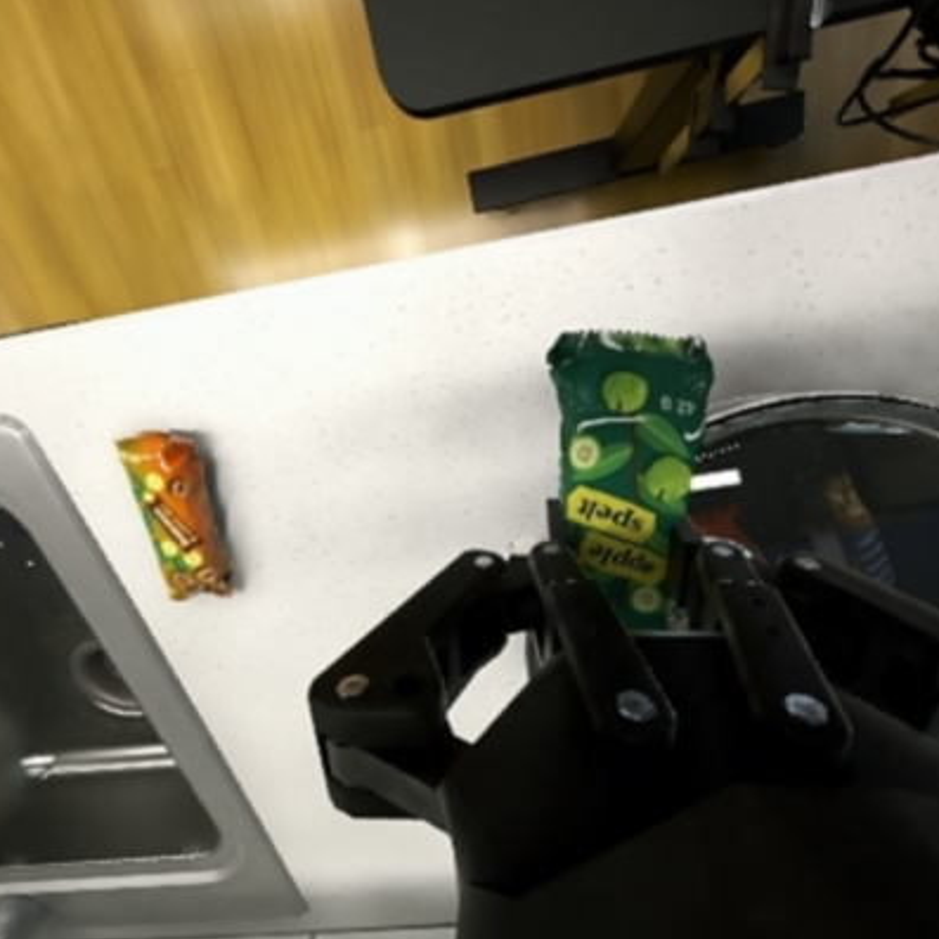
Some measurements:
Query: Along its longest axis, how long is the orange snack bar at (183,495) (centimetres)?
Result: Approximately 11.4 centimeters.
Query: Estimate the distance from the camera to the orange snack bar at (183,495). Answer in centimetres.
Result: Approximately 27.7 centimeters.
